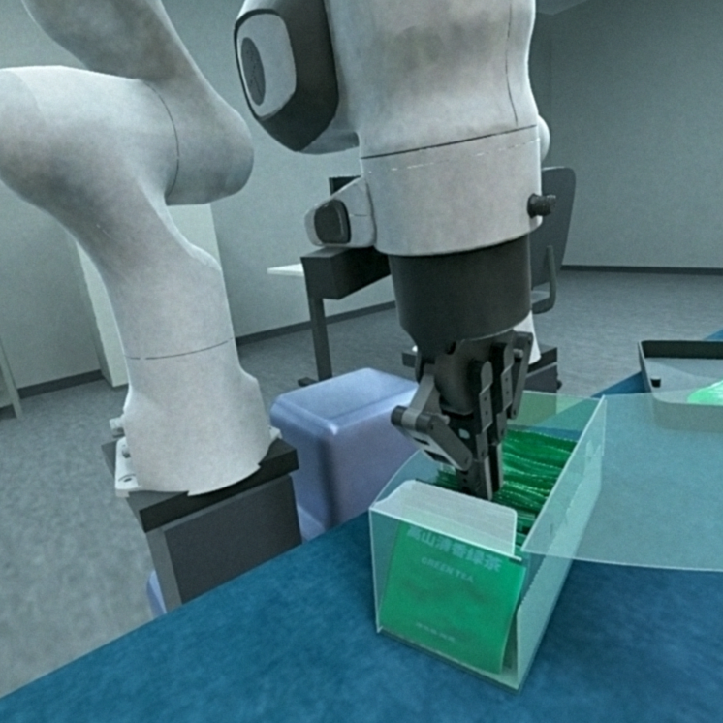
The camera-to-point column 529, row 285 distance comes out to 26.3cm.
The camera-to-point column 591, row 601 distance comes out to 34.1cm.
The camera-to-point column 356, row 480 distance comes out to 66.4cm.
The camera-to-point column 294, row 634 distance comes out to 34.0cm.
